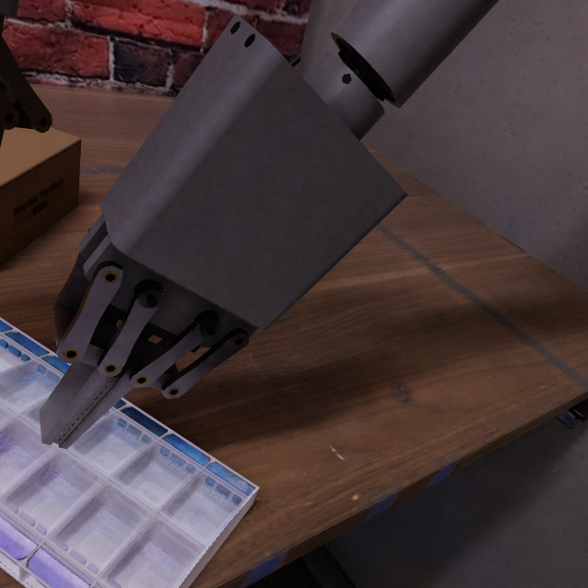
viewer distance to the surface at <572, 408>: 54.8 cm
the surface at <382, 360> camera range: 47.7 cm
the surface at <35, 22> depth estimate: 76.3 cm
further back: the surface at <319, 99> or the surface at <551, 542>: the surface at <551, 542>
